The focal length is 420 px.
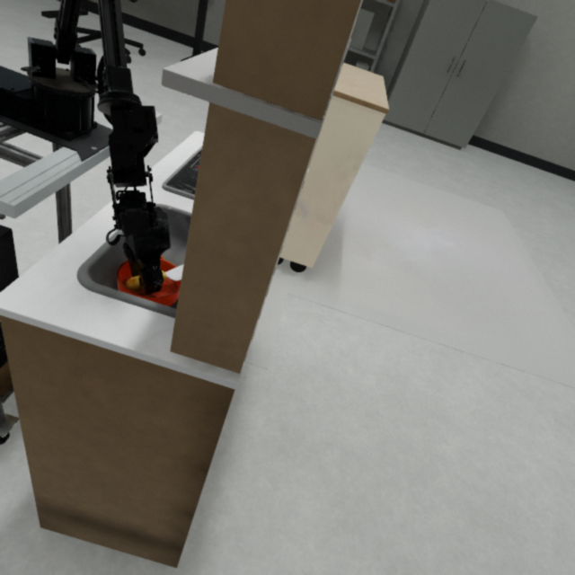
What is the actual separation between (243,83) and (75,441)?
559 mm

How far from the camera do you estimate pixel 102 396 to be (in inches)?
20.93

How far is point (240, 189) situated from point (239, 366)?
0.21m

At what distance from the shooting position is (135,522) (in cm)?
73.5

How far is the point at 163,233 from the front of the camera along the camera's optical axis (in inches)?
20.94

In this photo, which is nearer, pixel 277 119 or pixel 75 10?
pixel 277 119

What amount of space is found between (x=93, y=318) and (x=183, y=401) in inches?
5.69

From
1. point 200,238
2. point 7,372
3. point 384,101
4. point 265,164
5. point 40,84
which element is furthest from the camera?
point 384,101

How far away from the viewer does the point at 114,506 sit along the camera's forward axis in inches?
27.98

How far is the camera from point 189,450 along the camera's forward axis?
57.3cm

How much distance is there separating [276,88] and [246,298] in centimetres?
19.1

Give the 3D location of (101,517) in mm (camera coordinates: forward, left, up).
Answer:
(746, 333, -414)

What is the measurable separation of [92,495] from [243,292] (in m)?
0.54

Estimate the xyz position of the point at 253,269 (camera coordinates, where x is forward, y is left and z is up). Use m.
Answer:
(0.382, 0.031, 0.017)

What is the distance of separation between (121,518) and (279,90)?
76.2 centimetres

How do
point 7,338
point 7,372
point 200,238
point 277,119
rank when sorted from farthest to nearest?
point 7,372 > point 7,338 > point 200,238 > point 277,119

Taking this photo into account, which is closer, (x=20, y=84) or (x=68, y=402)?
(x=68, y=402)

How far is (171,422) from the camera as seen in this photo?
21.31 inches

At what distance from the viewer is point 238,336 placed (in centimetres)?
43.5

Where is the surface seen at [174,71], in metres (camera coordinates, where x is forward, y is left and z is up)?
(0.291, 0.079, 0.151)

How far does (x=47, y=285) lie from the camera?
0.49 m

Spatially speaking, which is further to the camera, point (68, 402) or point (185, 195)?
point (185, 195)

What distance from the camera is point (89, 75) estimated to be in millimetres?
682
